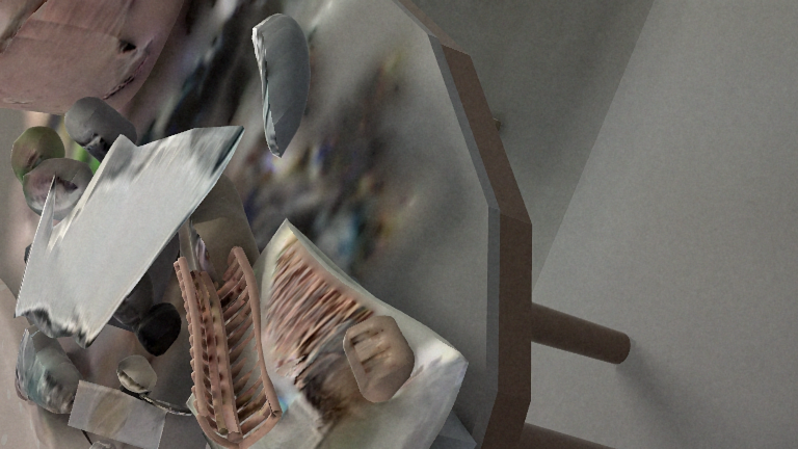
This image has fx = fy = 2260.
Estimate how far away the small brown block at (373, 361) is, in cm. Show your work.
Real span ≈ 3.7 cm
Edge pixels: (353, 372), (408, 344)
Span in pixels = √((408 - 353)² + (372 - 344)²) = 62 px
Distance = focal length · real span / span in pixels = 2260 · 3.7 / 62 = 134.9 cm
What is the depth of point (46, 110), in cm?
166.2
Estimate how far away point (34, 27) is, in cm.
158.4
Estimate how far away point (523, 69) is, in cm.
255.1
